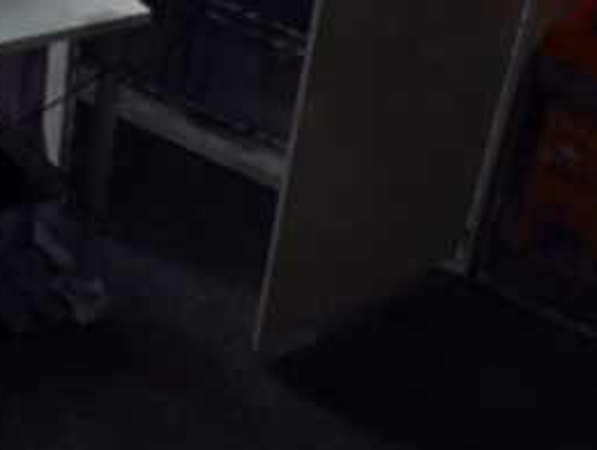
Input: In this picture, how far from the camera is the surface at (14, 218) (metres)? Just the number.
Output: 3.27
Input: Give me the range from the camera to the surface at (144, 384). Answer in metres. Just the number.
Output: 3.13
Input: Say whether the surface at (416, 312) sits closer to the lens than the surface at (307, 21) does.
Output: Yes.
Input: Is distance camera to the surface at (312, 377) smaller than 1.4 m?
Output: No.
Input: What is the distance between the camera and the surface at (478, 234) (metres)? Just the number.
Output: 3.55
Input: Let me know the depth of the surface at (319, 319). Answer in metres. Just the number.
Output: 3.30
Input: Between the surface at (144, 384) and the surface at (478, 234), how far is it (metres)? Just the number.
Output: 0.90
